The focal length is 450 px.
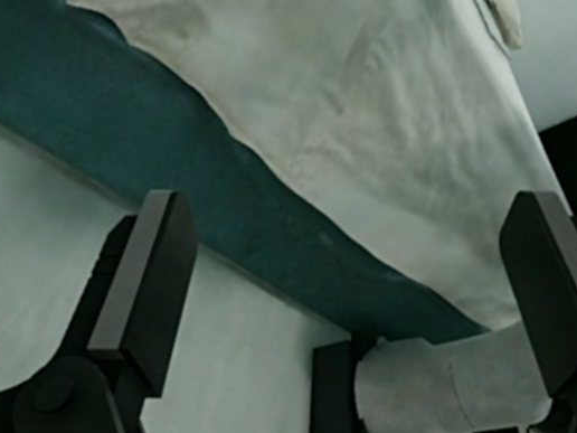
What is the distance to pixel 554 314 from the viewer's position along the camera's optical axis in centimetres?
8.5

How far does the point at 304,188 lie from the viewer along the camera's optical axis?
501 millimetres

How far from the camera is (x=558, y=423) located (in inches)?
52.52

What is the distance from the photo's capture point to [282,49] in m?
0.384

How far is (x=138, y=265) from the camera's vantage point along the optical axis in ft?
0.291

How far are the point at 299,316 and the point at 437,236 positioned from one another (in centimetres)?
29.3

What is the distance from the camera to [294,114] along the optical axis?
430 millimetres

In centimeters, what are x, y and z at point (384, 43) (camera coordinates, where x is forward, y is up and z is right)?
(37.2, 15.3, 8.5)

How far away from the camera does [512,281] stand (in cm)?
10.4

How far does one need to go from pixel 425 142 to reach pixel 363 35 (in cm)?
13.6

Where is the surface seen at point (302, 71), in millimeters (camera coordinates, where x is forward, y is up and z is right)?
(397, 134, 15)

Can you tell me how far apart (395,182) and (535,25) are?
1.149m

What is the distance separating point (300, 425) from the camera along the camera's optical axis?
0.686m

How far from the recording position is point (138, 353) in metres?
0.083

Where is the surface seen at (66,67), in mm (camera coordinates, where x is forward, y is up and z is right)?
(403, 135, -193)
